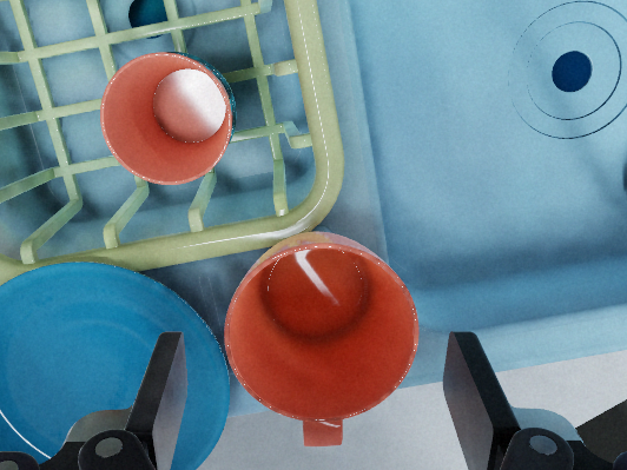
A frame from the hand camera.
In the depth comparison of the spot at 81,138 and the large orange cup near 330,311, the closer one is the large orange cup near 330,311.
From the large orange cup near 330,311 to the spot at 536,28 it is 15.2 centimeters.
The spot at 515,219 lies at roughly 28.1 centimeters from the camera.
